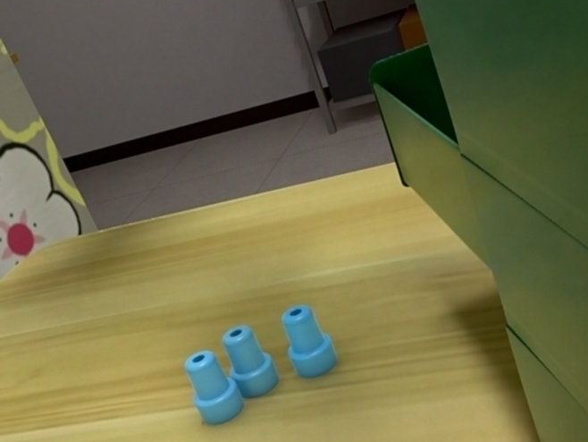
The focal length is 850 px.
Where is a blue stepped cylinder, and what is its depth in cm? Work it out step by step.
Position in the image: (205, 378)
Endpoints: (195, 354), (228, 420)
Size in pixels = √((228 − 195)² + (420 − 354)²) = 74 px
Physical size ≈ 4.2 cm
Distance = focal length × physical size ÷ size in pixels = 850 × 4.2 ÷ 74 = 48.2 cm
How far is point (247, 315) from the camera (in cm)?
59.2
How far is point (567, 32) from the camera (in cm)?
18.4
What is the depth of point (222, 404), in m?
0.478
